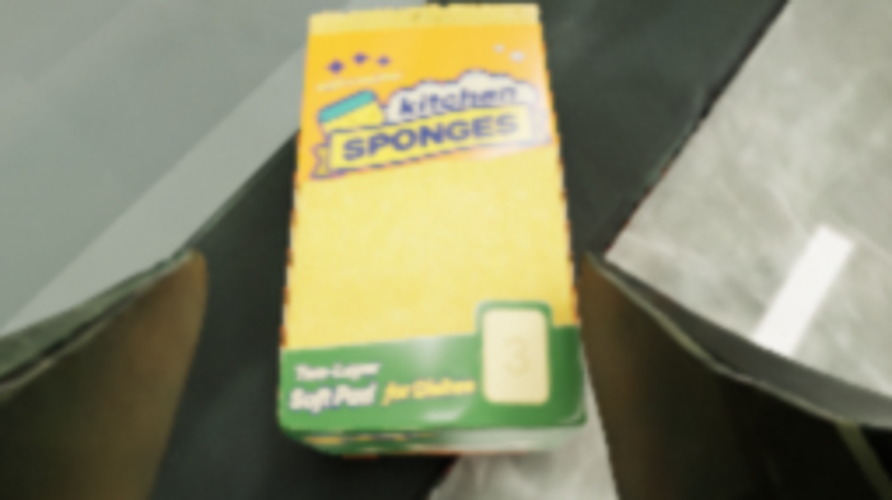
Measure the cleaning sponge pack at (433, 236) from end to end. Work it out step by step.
Physical span ≈ 12.8 cm
Endpoints: (433, 3), (433, 454)
Span in pixels = 454 - 3 = 451 px
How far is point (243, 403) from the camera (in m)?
0.21
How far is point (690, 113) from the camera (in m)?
0.25
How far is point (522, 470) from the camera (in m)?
0.20
